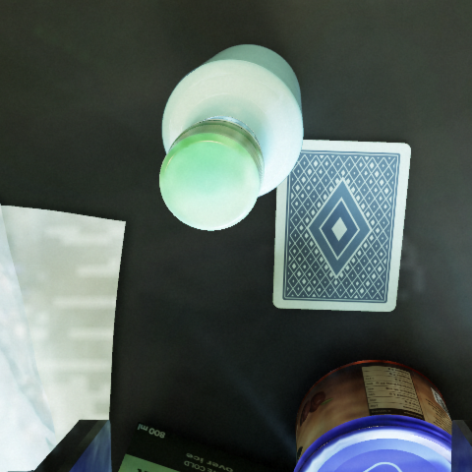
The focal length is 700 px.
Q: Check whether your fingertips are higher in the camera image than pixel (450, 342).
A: no
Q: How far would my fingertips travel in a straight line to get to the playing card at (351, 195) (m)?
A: 0.173 m
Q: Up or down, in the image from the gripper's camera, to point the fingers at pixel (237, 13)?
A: up
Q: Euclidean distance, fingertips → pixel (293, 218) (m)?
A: 0.169 m
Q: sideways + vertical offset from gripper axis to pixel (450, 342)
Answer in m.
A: 0.087 m to the right; 0.019 m down
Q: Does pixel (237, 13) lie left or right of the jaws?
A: left
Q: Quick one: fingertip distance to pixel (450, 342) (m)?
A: 0.200 m
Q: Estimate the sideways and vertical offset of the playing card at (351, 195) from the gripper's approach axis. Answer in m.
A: 0.032 m to the right; 0.059 m up
